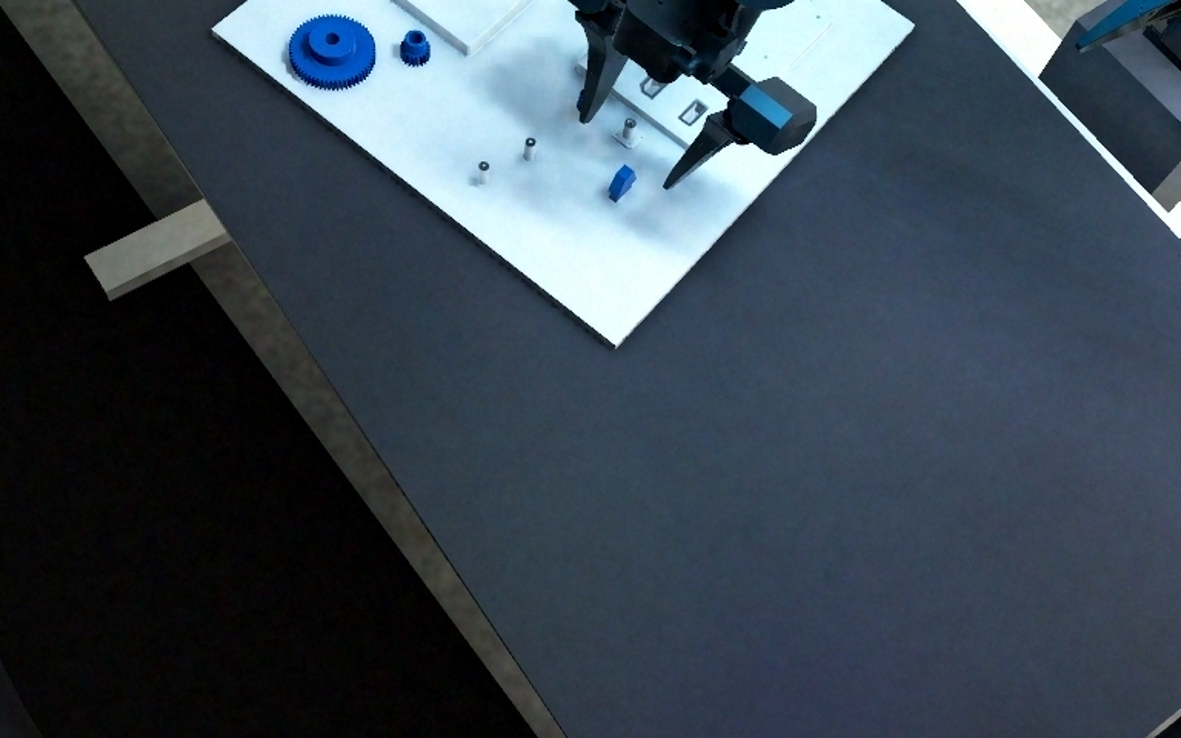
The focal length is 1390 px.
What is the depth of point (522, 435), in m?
0.922
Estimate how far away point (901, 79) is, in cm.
108.9
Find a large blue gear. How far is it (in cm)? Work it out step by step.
Pixel: (316, 59)
Edge pixels: (289, 52), (376, 52)
Size in pixels = 376 - 289 = 87 px
True size ~ 6.3 cm
Depth = focal length * true size / size in pixels = 1390 * 6.3 / 87 = 100.7 cm
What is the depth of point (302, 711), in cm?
166.4
